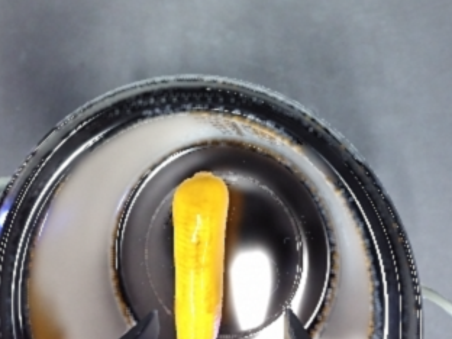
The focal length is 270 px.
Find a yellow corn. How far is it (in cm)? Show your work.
Pixel: (197, 290)
Opposite edges: (175, 264), (223, 264)
Apparent span = 223 - 175 = 48 px
Actual span: about 3.5 cm
Distance from the camera = focal length * actual span / apparent span = 270 * 3.5 / 48 = 19.7 cm
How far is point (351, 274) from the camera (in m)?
0.18
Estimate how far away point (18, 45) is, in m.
0.32
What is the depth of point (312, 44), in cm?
27.6
